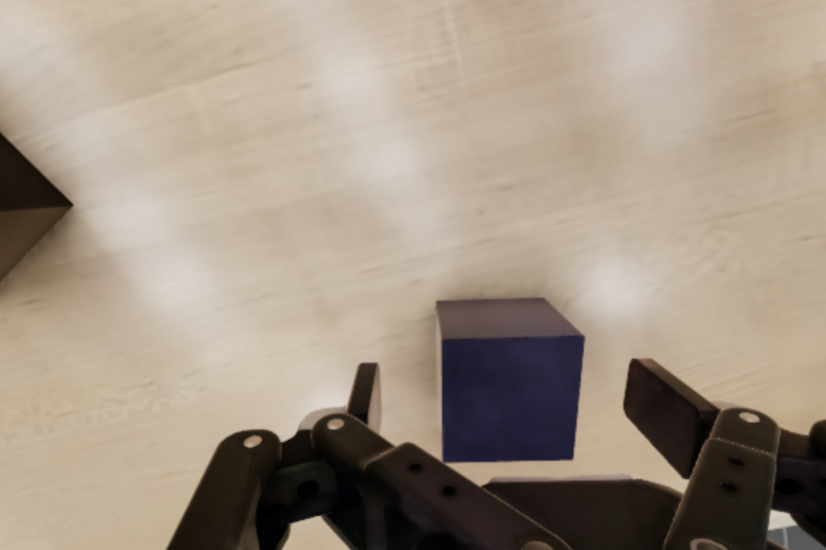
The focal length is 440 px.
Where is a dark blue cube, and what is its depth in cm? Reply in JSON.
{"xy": [522, 390], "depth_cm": 15.5}
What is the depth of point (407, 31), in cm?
16.6
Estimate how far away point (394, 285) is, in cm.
19.5
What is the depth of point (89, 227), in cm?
18.8
